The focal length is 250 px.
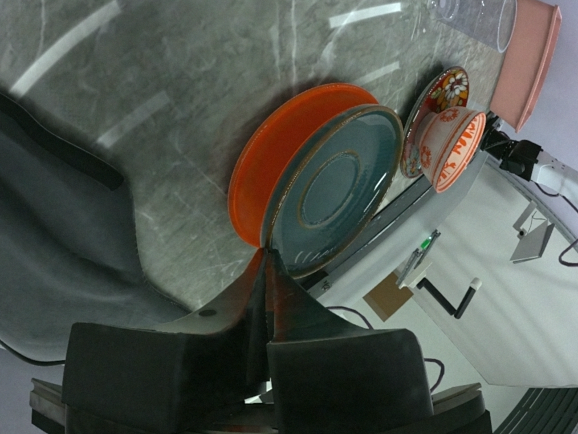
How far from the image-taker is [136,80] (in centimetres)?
9.1

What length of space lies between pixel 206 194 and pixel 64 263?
0.104 metres

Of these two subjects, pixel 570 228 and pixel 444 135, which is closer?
pixel 444 135

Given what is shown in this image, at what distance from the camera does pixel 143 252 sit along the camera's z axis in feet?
0.528

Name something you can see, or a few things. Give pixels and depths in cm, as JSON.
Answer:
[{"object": "pink compartment tray", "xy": [517, 109], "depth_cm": 33.0}, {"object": "blue grey plate", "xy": [339, 160], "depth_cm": 16.2}]

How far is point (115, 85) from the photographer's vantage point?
86 mm

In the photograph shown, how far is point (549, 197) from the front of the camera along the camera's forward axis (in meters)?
0.551

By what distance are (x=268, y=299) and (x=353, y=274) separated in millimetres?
460

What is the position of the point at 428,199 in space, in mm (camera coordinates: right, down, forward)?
(305, -39, 491)

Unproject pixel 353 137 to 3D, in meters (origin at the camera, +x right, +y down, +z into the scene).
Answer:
(0.042, -0.052, 0.155)

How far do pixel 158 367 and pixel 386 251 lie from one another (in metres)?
0.590

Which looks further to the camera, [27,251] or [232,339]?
[27,251]

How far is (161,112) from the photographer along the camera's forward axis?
110 millimetres

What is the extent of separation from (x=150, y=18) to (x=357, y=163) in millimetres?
161

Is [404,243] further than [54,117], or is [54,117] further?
[404,243]

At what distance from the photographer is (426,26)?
0.161m

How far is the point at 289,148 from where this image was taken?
0.570 ft

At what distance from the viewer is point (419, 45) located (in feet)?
0.573
